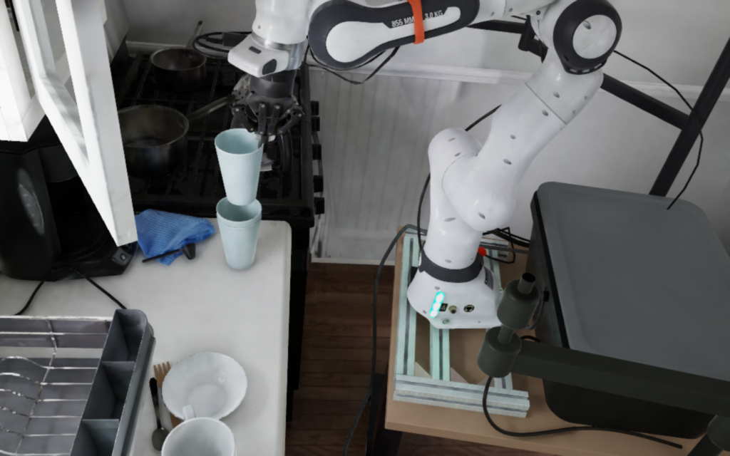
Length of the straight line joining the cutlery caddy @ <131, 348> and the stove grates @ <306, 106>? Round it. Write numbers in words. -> Ninety-six centimetres.
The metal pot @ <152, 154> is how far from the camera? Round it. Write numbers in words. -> One hundred thirty-eight centimetres.
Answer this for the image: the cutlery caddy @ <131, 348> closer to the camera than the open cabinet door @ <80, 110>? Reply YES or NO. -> NO.
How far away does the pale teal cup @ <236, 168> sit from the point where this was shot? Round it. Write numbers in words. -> One hundred eleven centimetres.
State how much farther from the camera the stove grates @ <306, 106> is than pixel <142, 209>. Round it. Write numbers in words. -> Thirty-seven centimetres.
